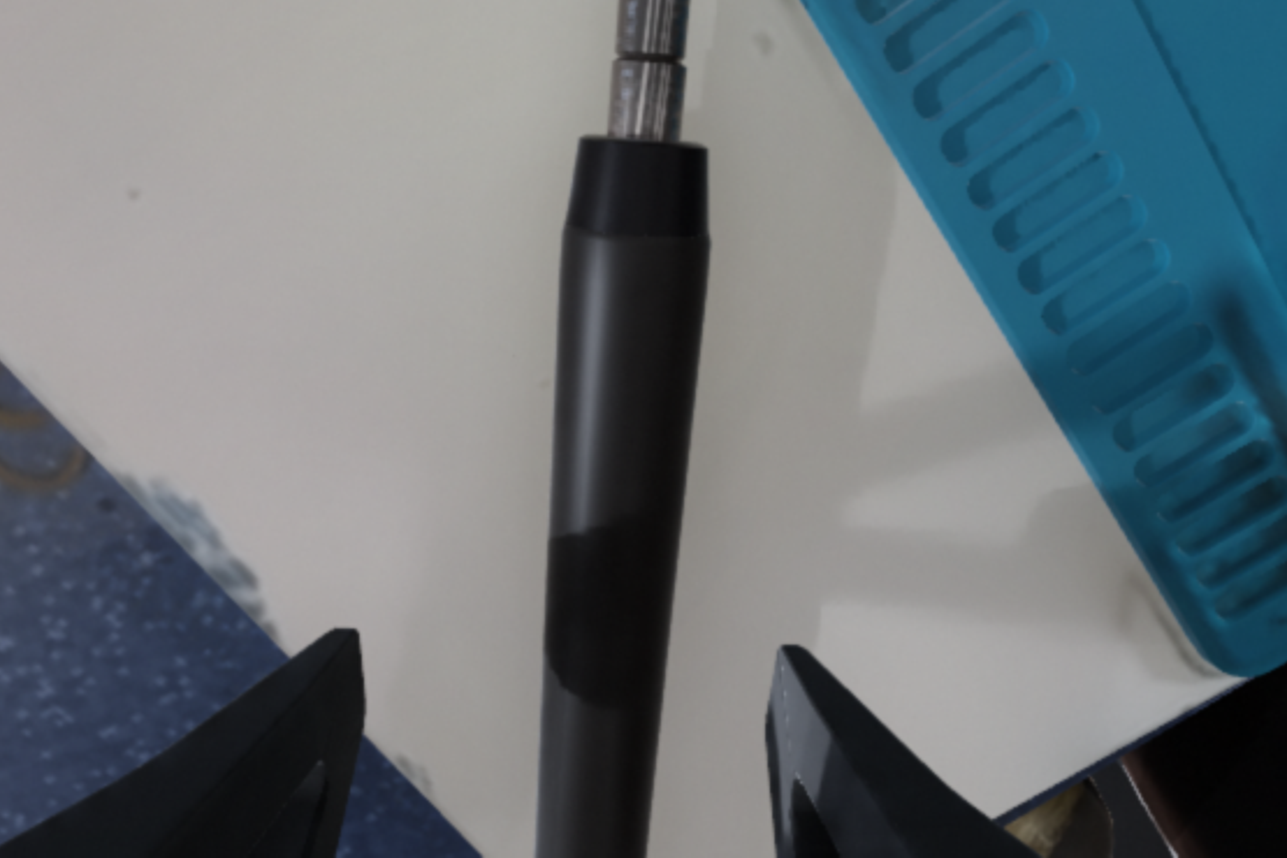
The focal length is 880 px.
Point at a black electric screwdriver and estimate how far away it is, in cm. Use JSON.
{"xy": [636, 406], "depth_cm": 10.2}
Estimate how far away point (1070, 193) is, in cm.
11.1
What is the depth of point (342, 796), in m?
0.099
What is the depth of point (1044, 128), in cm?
10.8
